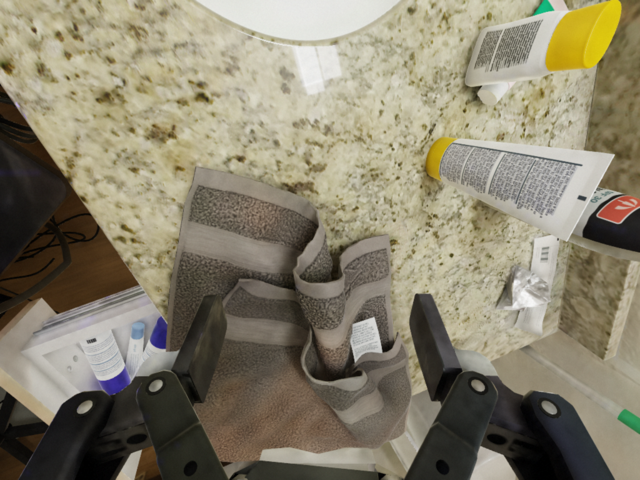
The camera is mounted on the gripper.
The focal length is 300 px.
What's the spacing between the jaw tips and the white tube located at (559, 187)? A rough figure will do. approx. 19 cm
How far forward must the end effector still travel before its fingertips come level with point (630, 129)? A rough figure will do. approx. 23 cm
Should you shift left or right to be lined up with point (630, 129)? right
How much left-right adjustment before the fingers are lined up with point (608, 101)? A rough figure will do. right: 32 cm
